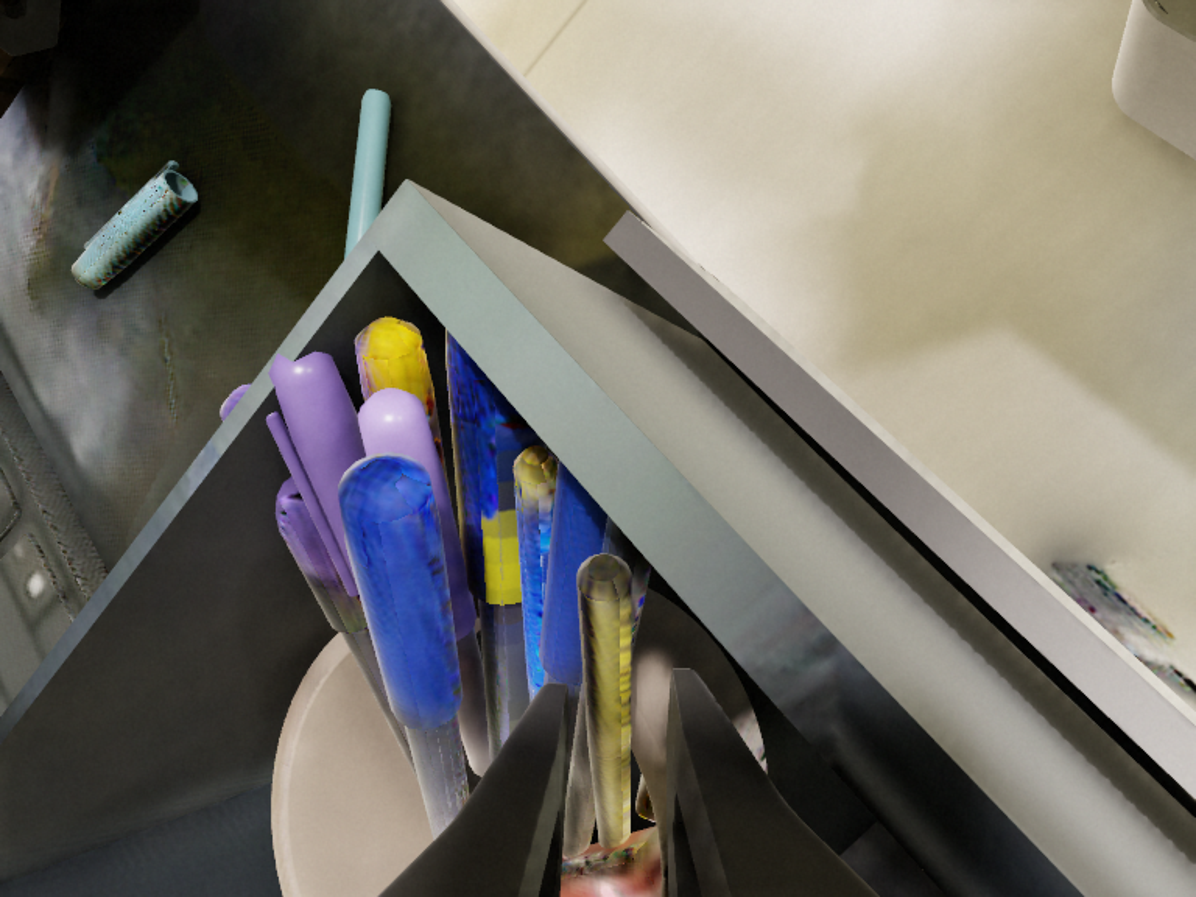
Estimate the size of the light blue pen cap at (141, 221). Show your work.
Real size: about 4.8 cm
Opposite edges: (78, 282), (185, 179)
Size in the image = sqrt((185 - 78)^2 + (282 - 179)^2) = 149 px
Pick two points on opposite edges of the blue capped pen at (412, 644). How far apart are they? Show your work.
Real size: about 1.0 cm
Opposite edges: (375, 651), (456, 637)
Size in the image = sqrt((456 - 375)^2 + (651 - 637)^2) = 82 px
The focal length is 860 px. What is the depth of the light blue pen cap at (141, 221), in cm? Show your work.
Distance = focal length * real size / size in the image = 860 * 4.8 / 149 = 27.7 cm
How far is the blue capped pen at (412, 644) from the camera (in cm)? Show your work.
Distance = focal length * real size / size in the image = 860 * 1.0 / 82 = 10.5 cm
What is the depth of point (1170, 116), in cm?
78.6
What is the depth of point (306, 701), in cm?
16.5
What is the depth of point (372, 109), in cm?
22.6
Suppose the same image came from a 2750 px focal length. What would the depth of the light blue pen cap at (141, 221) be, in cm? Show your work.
Distance = focal length * real size / size in the image = 2750 * 4.8 / 149 = 88.6 cm
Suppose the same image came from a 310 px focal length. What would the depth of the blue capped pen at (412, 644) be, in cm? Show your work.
Distance = focal length * real size / size in the image = 310 * 1.0 / 82 = 3.8 cm
